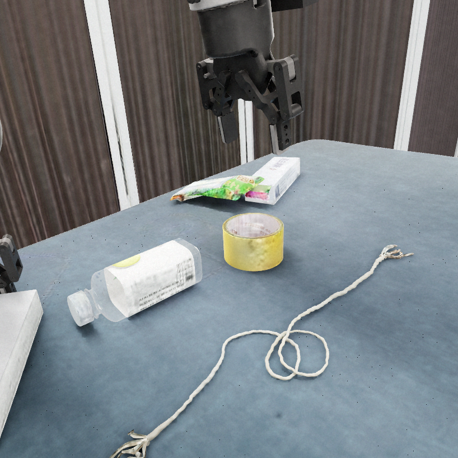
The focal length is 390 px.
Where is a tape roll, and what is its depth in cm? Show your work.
Position in the image: (265, 246)
Edges: (223, 241), (283, 241)
Size in pixels = 283 - 223 = 60 px
Real size ≈ 8.7 cm
Depth = focal length · real size / size in pixels = 390 · 8.7 / 60 = 56.5 cm
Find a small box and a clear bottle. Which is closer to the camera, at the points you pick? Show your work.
Small box: at (284, 176), depth ≈ 82.2 cm
Clear bottle: at (113, 298), depth ≈ 47.8 cm
Comparison: 47.8 < 82.2
Answer: clear bottle
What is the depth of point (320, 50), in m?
1.432
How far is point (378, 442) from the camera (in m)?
0.328
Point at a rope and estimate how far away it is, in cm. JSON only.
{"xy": [152, 435], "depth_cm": 34.9}
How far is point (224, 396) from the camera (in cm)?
38.5
